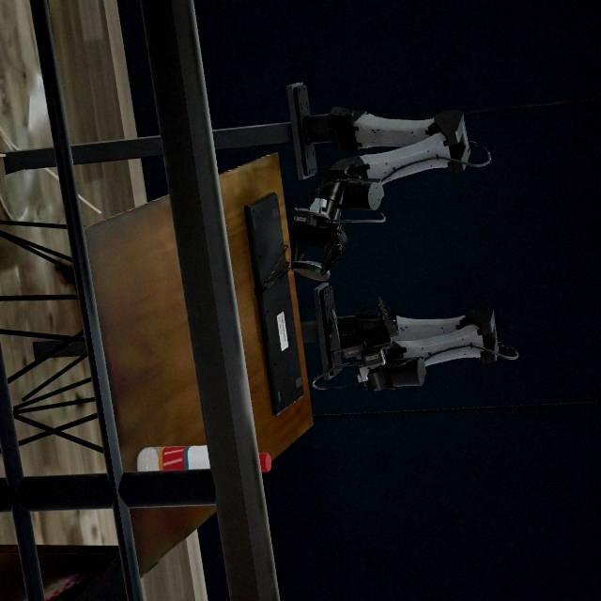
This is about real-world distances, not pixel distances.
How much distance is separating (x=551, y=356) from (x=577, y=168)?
19.97 inches

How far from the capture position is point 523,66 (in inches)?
179.44

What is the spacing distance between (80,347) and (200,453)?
4.303 ft

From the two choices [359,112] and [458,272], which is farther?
[458,272]

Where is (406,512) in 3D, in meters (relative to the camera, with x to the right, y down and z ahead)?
(0.293, 0.588, 4.932)

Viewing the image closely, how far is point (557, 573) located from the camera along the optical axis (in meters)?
4.835

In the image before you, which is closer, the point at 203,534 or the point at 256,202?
the point at 256,202

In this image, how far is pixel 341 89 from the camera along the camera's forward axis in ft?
15.485

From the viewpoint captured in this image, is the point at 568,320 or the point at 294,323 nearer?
the point at 294,323

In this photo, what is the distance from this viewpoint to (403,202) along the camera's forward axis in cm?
473.6

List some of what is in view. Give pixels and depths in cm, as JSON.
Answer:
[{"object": "black keyboard", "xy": [270, 284], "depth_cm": 361.9}]

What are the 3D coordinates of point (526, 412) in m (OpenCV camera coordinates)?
(0.605, 0.301, 4.761)

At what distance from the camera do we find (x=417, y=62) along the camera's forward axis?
182.70 inches

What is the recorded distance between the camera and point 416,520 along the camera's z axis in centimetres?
492.8

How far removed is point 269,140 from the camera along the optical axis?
3.978 metres

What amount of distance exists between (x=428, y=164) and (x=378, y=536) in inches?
62.89

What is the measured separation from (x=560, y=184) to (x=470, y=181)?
0.772 ft

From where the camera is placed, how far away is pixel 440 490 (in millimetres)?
4886
